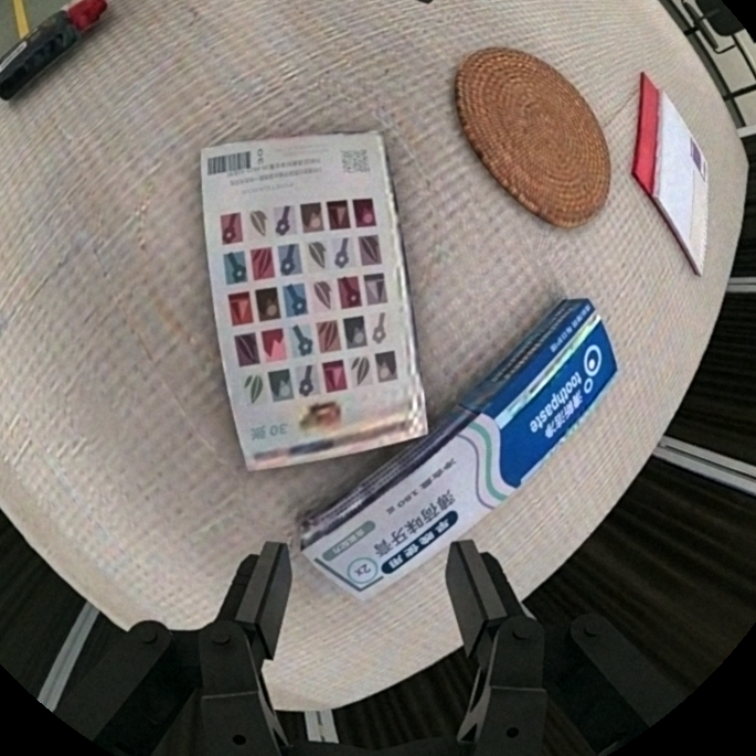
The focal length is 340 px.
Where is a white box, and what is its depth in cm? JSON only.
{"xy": [284, 268], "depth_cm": 15.5}
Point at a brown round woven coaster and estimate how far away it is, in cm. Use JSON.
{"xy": [552, 145], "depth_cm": 19.4}
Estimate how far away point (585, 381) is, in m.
0.178
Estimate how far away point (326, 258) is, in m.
0.159
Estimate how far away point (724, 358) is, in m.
0.491
